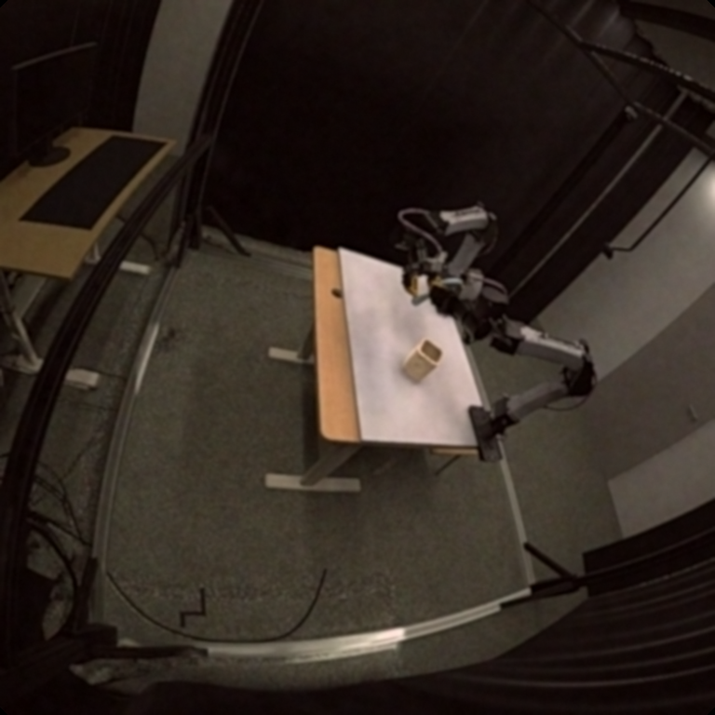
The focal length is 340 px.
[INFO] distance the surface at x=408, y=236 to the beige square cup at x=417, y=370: 0.401 meters
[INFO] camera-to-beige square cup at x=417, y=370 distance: 1.036 meters
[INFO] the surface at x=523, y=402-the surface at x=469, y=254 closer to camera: the surface at x=523, y=402
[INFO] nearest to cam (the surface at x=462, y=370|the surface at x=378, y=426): the surface at x=378, y=426
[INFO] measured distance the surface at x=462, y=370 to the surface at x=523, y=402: 0.343 meters
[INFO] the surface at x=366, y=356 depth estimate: 1.043 meters
